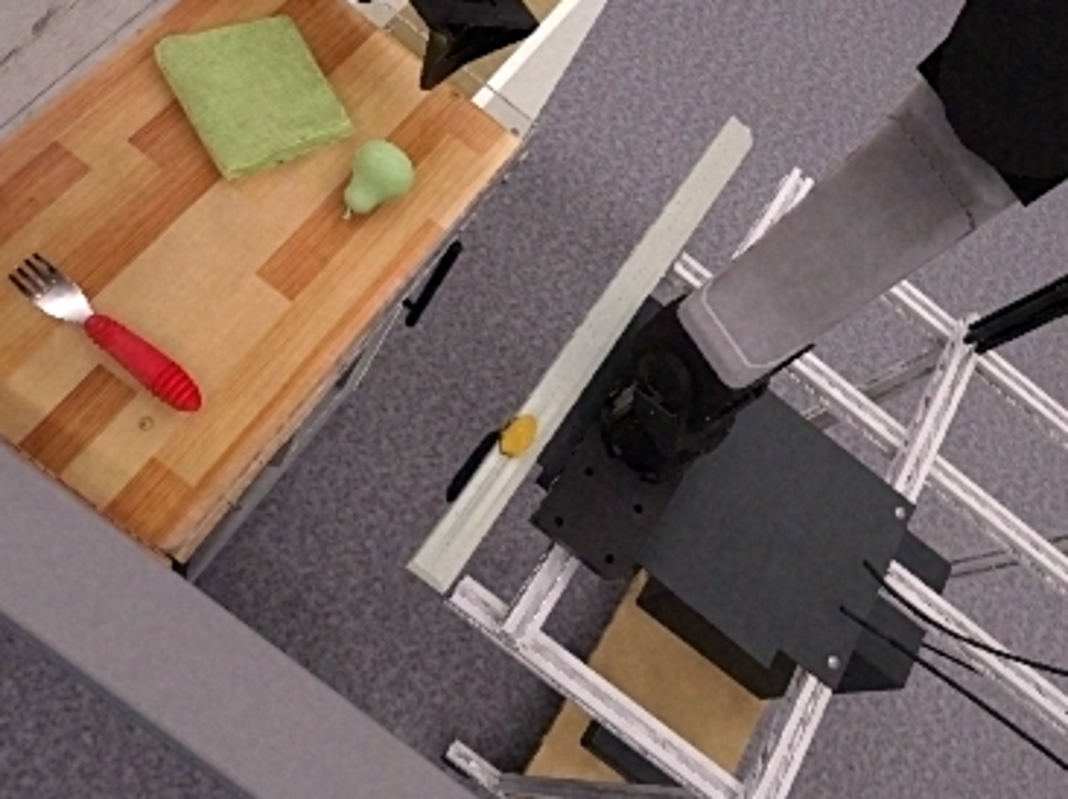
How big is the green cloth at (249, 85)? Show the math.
Real span: about 10.6 cm
Edge pixels: (218, 29), (291, 158)
Apparent span = sqrt((291 - 218)^2 + (158 - 29)^2) = 148 px
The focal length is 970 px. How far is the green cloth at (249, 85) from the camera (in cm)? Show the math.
Depth = focal length * real span / apparent span = 970 * 10.6 / 148 = 69.5 cm
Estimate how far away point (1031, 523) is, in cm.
156.4
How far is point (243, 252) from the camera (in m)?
0.639
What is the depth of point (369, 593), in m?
1.195
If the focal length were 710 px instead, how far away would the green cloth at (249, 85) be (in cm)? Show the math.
Depth = focal length * real span / apparent span = 710 * 10.6 / 148 = 50.9 cm
